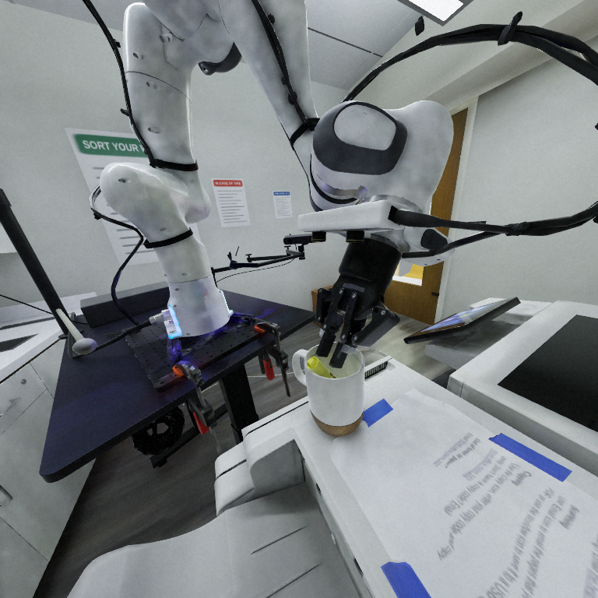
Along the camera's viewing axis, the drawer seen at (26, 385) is 90.7cm out.
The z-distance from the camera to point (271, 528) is 25.6cm.
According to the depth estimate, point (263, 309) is 73.9cm from the camera.
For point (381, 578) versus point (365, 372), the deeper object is point (365, 372).
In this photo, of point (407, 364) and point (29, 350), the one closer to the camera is point (29, 350).
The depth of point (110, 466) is 122.7cm.
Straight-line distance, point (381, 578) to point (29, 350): 163.2cm.
